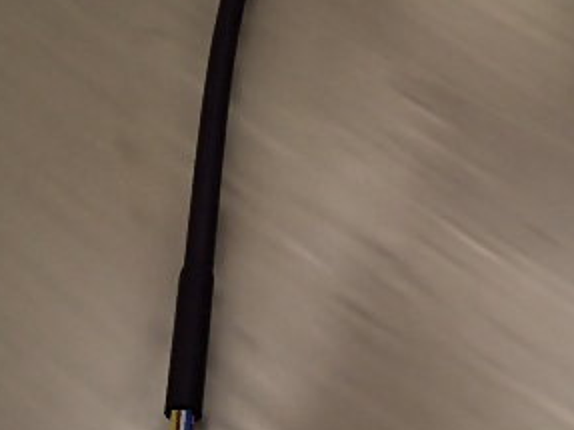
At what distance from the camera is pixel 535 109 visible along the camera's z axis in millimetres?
241

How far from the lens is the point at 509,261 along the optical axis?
0.220 meters

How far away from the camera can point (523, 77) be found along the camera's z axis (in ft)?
0.807

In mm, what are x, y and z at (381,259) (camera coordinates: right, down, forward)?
(15, 7, 220)

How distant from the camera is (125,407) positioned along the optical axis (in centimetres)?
20.4

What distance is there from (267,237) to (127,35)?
54 millimetres

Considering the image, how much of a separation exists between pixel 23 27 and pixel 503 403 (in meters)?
0.116

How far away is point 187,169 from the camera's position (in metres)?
0.233

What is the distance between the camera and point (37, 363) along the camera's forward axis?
8.22 inches

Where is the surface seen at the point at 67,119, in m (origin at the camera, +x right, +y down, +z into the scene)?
(-0.038, -0.017, 0.240)

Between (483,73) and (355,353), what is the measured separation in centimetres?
6.6

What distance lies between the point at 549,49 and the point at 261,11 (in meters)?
0.055

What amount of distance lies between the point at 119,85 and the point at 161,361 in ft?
0.196

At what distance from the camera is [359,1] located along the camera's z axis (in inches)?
10.20

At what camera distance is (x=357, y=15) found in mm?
257

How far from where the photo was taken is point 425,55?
25.0cm

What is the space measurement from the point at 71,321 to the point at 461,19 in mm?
95

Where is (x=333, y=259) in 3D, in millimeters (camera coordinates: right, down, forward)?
(8, 7, 220)
